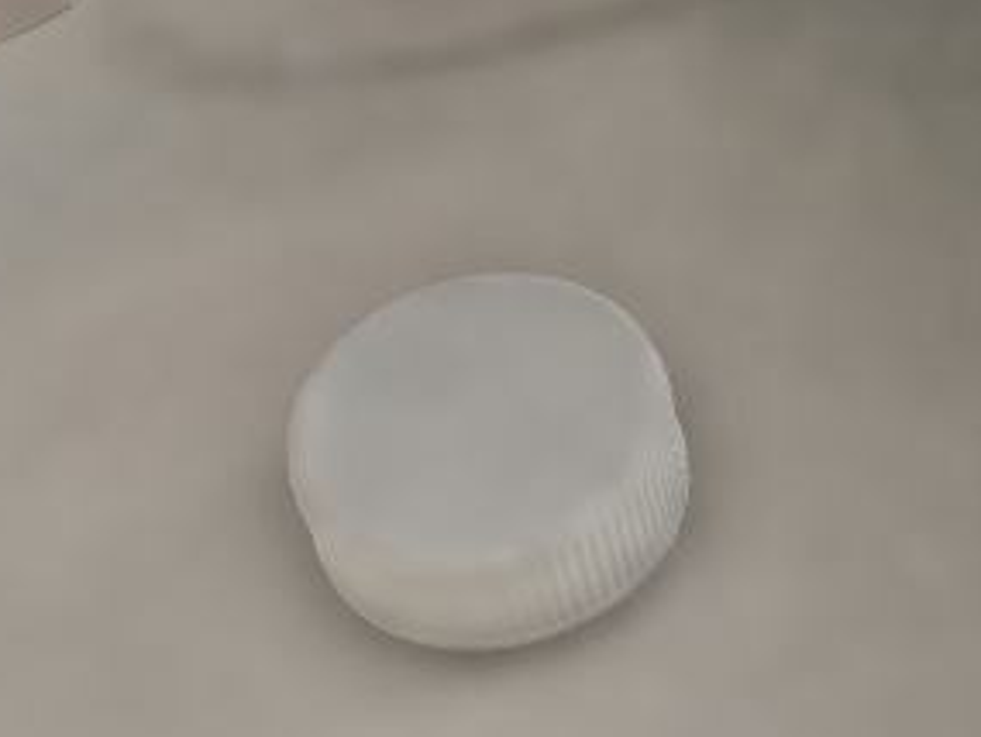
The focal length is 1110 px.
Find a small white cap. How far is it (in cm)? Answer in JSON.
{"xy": [518, 421], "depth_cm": 7.5}
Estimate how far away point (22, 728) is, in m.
0.074
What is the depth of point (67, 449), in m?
0.095
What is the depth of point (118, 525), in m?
0.087
